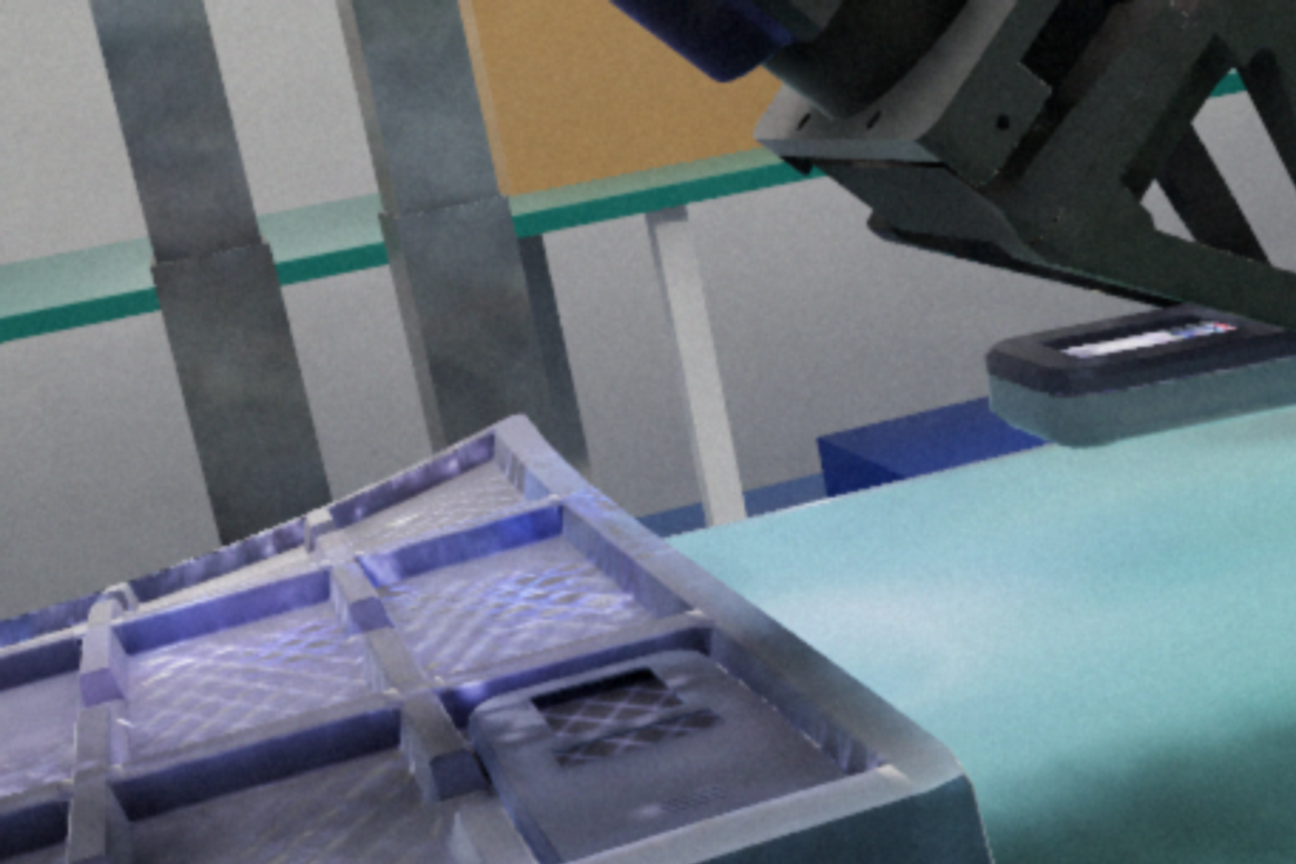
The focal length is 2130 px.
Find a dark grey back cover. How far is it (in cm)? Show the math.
Position in the image: (558, 819)
Endpoints: (497, 790), (772, 705)
Apparent size = √((772 − 497)² + (790 − 705)²) = 288 px
Physical size ≈ 4.7 cm
Depth = focal length × physical size ÷ apparent size = 2130 × 4.7 ÷ 288 = 34.8 cm
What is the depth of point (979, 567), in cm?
60.8
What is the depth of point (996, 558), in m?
0.61
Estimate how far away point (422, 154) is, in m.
0.84
